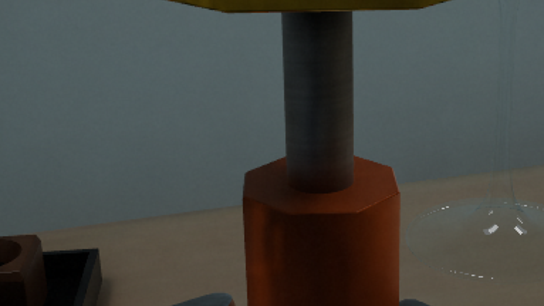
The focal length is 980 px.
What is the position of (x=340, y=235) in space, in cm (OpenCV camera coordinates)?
(0.7, 0.8, 9.5)

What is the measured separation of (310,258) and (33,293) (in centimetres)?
25.9

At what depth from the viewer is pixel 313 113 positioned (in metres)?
0.096

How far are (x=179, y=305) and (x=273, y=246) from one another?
1.3cm

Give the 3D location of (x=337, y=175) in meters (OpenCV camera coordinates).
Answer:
(0.007, 0.002, 0.098)

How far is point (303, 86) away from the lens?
0.095 meters

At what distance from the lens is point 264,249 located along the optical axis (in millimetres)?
99

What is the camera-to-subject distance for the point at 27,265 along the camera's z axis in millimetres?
334

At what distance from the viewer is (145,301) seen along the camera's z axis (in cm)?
36.2

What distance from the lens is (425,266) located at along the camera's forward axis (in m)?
0.375

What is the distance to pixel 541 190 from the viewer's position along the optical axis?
1.437 feet

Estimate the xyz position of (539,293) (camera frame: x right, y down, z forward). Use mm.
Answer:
(98, 52, 351)

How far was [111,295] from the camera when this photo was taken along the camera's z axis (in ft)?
1.205

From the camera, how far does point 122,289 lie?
0.371 meters

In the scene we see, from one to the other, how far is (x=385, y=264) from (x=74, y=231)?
33.5cm
